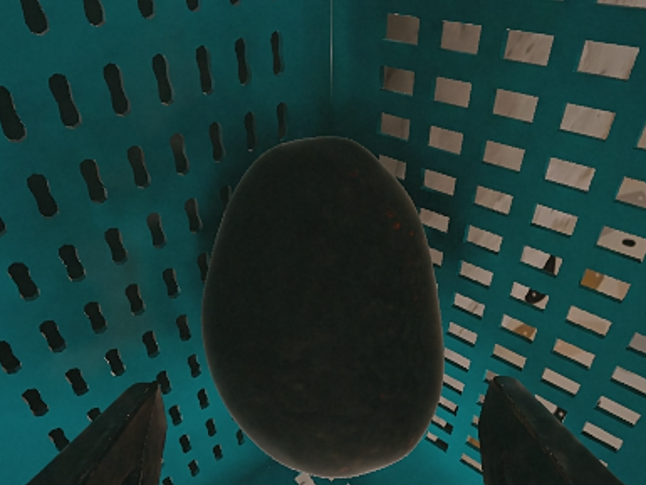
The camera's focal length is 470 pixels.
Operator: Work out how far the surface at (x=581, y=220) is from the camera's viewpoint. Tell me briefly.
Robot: Close to 95 mm.
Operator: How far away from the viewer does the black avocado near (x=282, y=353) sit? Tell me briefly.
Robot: Around 99 mm.
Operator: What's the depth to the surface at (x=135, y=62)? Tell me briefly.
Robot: About 89 mm.
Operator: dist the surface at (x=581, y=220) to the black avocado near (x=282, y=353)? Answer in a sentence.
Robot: It's about 67 mm.
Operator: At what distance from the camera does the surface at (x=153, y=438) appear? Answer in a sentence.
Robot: It's roughly 98 mm from the lens.
